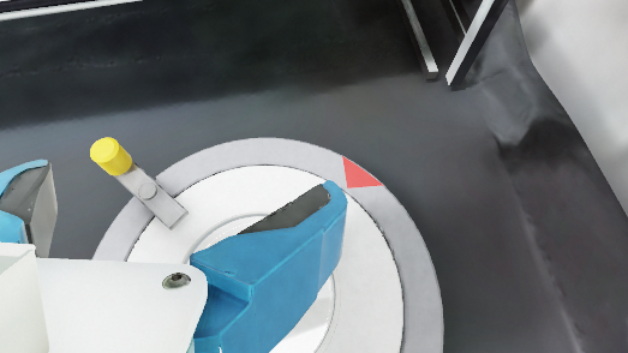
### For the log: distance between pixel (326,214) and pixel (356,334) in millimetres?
about 104 mm

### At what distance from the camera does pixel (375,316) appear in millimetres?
about 219 mm

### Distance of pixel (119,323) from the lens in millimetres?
about 84 mm

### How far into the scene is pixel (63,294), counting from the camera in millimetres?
about 92 mm

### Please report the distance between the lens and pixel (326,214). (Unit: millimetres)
about 144 mm

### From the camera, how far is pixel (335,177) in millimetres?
about 253 mm

